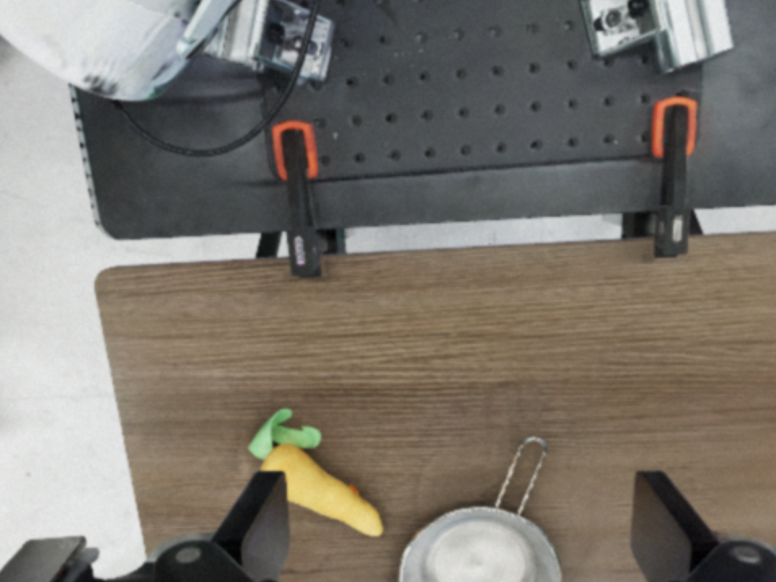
Input: Should you shift left or right to be lined up with the orange plush toy at pixel <335, 502>?
Output: left
Input: Should you shift left or right to be lined up with the silver pan at pixel <489, 556>?
Output: right
Input: Should you shift left or right to be lined up with the spot at pixel <346, 62>?
Output: left
Input: Should you shift left or right to be lined up with the spot at pixel <551, 480>?
Output: right
Input: Should you shift left or right to be lined up with the spot at pixel <463, 408>?
Output: right
Input: Is the silver pan at pixel <489, 556> beyond where the jaws end up after a 0.5 m advance along their pointing direction? Reply YES or NO.
Output: NO
Input: Checking: how far is the orange plush toy at pixel <335, 502> from my camera right now? Answer in m. A rough figure will do. Digits only.
Output: 0.54
